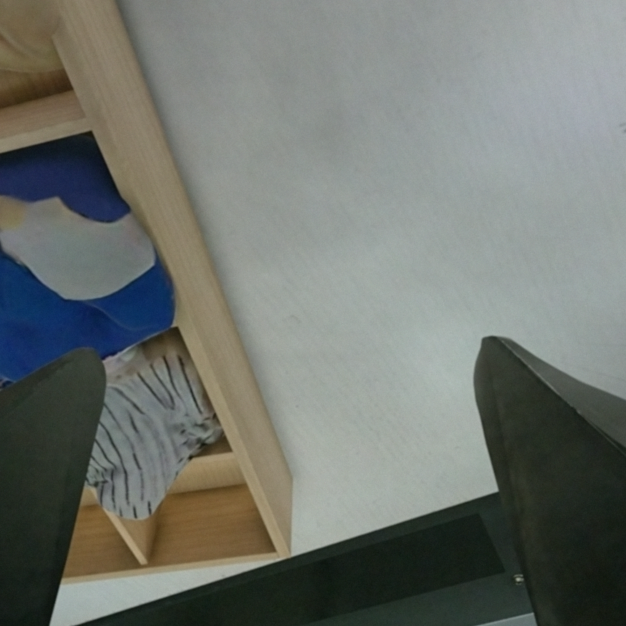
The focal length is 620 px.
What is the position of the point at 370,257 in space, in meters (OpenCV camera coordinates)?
(0.025, -0.024, 0.271)

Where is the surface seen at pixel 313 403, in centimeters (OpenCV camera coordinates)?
(0.0, 4.8, 32.4)

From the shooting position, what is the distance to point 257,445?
11.44 inches

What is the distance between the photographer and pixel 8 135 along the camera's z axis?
0.189 meters

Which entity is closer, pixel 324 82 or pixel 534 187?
pixel 324 82

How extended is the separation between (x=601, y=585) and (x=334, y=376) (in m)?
0.224

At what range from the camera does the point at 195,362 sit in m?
0.240

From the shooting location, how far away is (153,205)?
0.211 meters

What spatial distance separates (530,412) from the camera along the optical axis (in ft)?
0.384

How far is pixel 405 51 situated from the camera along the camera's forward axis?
22.1 cm

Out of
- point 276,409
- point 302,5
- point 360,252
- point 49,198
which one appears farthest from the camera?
point 276,409

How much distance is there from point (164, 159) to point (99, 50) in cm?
4.9

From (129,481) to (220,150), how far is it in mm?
138

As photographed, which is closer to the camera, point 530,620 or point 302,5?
point 302,5

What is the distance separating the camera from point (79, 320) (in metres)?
0.212

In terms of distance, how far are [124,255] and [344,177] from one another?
0.097 metres

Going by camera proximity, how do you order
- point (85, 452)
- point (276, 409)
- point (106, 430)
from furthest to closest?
point (276, 409)
point (106, 430)
point (85, 452)

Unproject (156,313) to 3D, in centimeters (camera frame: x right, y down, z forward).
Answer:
(-5.4, 0.0, 21.1)

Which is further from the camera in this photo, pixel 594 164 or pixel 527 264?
pixel 527 264

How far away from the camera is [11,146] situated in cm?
19.1

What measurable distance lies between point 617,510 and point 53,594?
10.5 centimetres

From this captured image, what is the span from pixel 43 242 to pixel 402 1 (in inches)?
5.59

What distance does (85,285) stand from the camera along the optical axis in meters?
0.195
